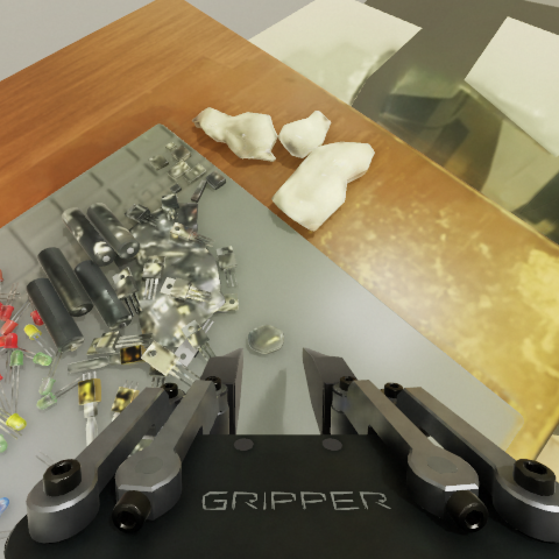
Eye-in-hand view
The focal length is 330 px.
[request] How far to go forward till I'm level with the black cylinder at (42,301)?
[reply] Roughly 1.9cm
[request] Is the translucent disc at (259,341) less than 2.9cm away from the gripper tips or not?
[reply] Yes
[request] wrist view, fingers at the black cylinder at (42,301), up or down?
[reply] Up
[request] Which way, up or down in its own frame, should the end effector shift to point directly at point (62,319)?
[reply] Up
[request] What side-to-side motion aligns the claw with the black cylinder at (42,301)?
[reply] 13.0cm to the left
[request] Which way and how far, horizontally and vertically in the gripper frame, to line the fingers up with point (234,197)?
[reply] 2.5cm to the left / 8.6cm up
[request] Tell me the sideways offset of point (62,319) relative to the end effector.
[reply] 11.7cm to the left
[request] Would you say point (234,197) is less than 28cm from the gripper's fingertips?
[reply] Yes
